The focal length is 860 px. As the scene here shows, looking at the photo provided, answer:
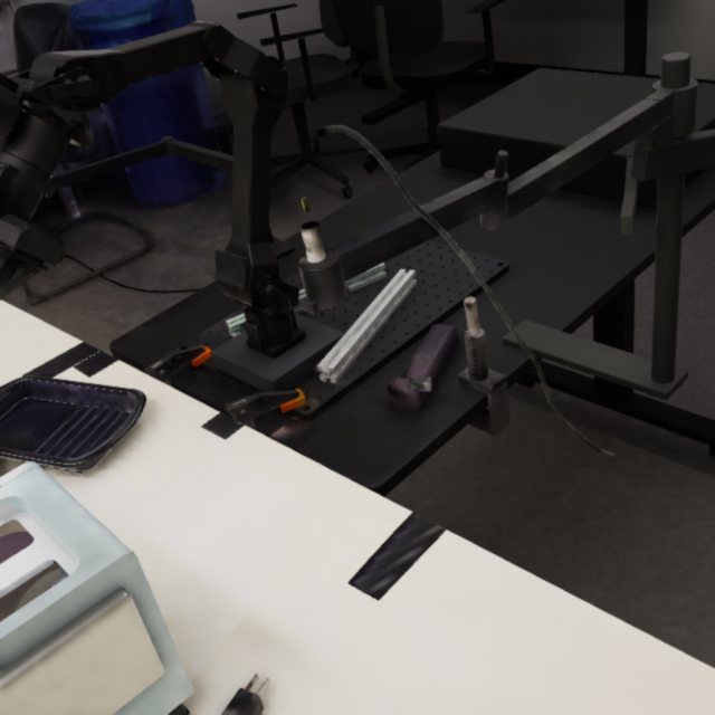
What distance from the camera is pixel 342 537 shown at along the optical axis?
35.09 inches

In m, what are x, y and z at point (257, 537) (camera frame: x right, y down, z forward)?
(-0.106, 0.191, 0.911)

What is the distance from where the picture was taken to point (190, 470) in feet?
3.355

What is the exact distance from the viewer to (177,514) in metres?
0.962

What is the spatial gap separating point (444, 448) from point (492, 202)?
150.7 cm

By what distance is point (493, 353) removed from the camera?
1.197m

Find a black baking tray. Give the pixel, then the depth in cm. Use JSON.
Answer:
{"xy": [79, 421], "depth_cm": 114.1}

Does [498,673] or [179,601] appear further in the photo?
[179,601]

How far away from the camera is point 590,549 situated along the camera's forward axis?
1.838m

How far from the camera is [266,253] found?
113.8cm

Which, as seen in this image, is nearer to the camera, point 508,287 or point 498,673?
point 498,673

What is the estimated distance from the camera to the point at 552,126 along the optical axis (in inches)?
63.33

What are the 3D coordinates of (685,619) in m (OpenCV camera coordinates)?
(0.631, 0.504, 1.657)

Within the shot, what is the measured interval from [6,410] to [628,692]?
2.888 ft

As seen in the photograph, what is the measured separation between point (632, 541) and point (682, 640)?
0.261 m

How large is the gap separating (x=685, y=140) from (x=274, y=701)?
0.678 meters

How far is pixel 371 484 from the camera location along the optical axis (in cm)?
101.9

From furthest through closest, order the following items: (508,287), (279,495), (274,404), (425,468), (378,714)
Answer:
(425,468)
(508,287)
(274,404)
(279,495)
(378,714)
